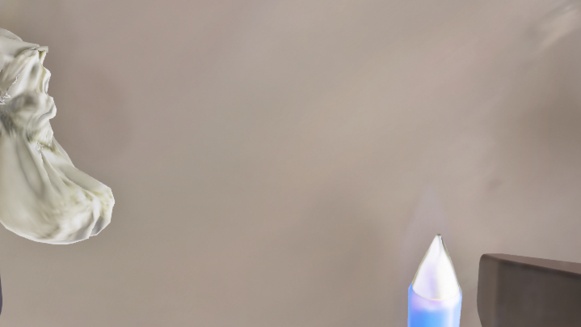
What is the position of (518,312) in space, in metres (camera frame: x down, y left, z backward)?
(0.022, -0.034, -0.142)

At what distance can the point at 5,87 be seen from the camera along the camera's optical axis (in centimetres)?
20.3

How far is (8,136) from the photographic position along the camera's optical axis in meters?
0.206

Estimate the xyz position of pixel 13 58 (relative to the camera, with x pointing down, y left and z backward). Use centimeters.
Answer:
(-2.2, 5.7, -19.7)

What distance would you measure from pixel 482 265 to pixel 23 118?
10.3cm

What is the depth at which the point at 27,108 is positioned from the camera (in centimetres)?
20.5

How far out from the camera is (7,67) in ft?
0.649

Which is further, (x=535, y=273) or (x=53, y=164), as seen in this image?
(x=53, y=164)

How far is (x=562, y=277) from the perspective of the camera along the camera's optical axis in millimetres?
126

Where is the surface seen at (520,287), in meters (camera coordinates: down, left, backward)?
(0.018, -0.034, -0.141)

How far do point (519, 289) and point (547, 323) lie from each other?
1.0 centimetres

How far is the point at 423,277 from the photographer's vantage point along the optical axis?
236mm

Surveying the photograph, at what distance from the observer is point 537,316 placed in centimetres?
13.5

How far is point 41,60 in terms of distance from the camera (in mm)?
207

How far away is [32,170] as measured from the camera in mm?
206

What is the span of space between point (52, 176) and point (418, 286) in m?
0.093

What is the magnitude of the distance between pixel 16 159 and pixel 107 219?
1.01 inches

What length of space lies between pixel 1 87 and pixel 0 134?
0.034ft

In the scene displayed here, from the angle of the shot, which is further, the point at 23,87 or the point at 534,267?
the point at 23,87

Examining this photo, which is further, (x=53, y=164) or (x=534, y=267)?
(x=53, y=164)

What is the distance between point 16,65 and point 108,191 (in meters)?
0.039
